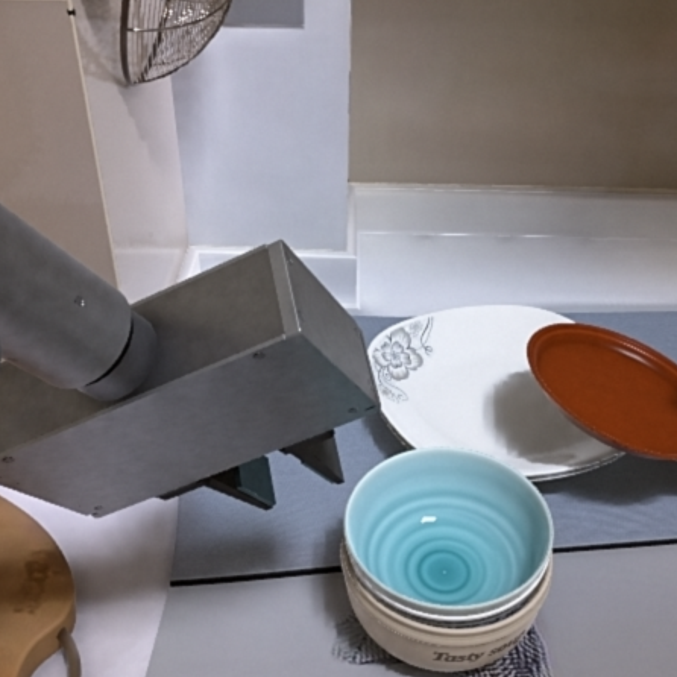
The cream bowl @ (433,651) sits eighteen inches from the camera.
The photo places point (192,378) at a depth of twelve inches.
Along the camera's viewing axis, the white bowl @ (456,620) is seventeen inches out.
Straight-line distance, the cream bowl @ (433,651) to the teal bowl @ (418,510): four inches.
